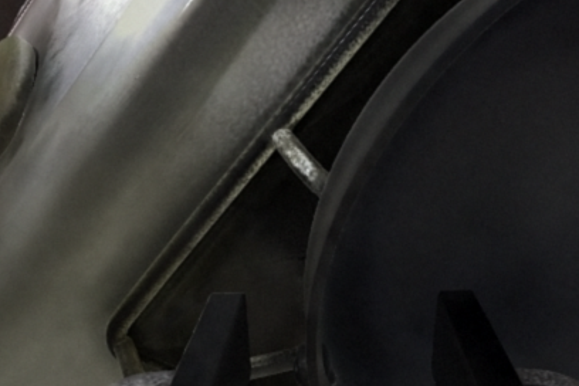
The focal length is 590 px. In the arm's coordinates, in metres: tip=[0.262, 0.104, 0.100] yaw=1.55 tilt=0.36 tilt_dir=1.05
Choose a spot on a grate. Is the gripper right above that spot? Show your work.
Grate: at (358, 26)
Spot straight below the gripper: (317, 283)
Error right in the image ≈ 0.039 m
Error up in the image ≈ 0.043 m
Image right, in the arm's axes = (cos(yaw), sin(yaw)) = (cos(1.55), sin(1.55)) = (0.021, 1.000)
Image up, in the arm's axes = (-sin(yaw), cos(yaw)) = (-1.000, 0.021)
Move = error right × image right + error up × image up = 0.039 × (0.021, 1.000) + 0.043 × (-1.000, 0.021) = (-0.042, 0.040) m
Goal = tip + move = (0.262, 0.104) + (-0.042, 0.040) = (0.220, 0.144) m
Distance to move = √((-0.042)² + 0.040²) = 0.058 m
Lined up (within 0.02 m)? 0.058 ≥ 0.02, so no
